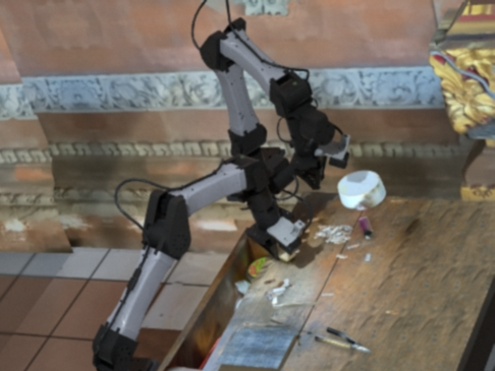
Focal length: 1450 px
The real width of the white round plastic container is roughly 10 cm.
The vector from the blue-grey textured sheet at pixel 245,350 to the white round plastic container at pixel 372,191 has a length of 57 cm.
